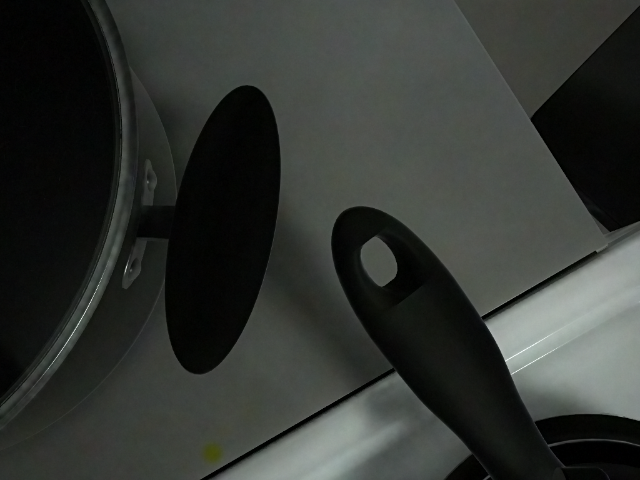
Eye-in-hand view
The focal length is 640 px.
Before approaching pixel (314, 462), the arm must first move 0.6 cm right and 13.9 cm down.
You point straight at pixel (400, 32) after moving 5.0 cm right and 3.4 cm up.
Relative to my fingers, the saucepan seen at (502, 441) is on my right.
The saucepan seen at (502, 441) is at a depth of 21.0 cm.
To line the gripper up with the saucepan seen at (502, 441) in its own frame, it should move 6.8 cm right and 7.0 cm down.
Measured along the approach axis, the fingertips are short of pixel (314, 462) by 13.8 cm.
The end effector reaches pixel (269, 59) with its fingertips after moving 1.7 cm left, 2.2 cm up and 25.1 cm forward.
